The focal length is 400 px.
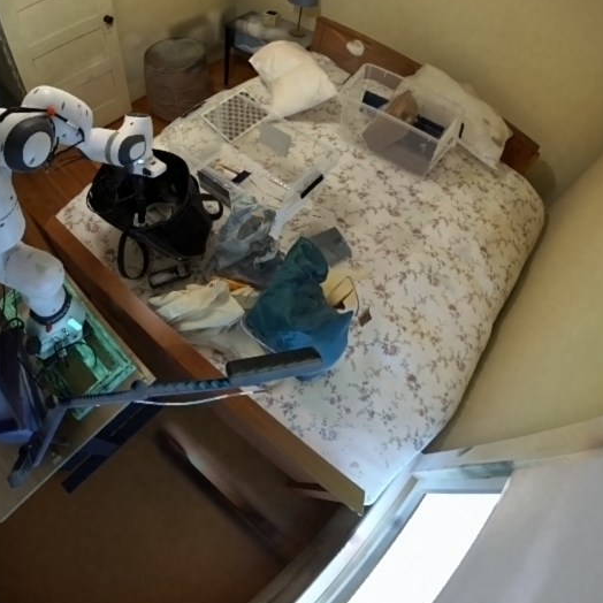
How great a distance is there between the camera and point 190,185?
1096 mm

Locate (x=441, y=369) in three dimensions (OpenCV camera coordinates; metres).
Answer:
(0.509, 0.243, 1.369)

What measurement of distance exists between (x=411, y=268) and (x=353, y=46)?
4.793 ft

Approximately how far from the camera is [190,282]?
1.309m

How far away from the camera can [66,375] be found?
3.491 feet

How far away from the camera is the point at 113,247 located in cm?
131.2

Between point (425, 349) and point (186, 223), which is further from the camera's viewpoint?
point (425, 349)

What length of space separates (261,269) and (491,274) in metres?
1.015

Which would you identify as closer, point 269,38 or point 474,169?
point 474,169

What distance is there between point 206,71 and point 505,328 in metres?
2.455

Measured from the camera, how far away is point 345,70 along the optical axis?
2185 millimetres

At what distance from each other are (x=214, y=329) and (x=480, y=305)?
1.051m

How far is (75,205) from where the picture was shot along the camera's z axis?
1.341m

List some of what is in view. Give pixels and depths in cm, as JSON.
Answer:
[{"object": "clear bin", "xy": [378, 124], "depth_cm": 156.7}, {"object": "grey plastic bag", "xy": [244, 241], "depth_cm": 115.4}, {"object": "dark teal bag", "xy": [317, 321], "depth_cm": 101.2}, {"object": "white pillow", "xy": [300, 75], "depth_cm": 162.5}]

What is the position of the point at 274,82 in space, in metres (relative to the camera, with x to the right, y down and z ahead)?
(-0.111, -1.060, 1.725)

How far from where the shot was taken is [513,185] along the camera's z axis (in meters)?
1.842

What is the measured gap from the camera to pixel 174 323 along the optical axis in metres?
1.136

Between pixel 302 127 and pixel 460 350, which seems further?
pixel 302 127
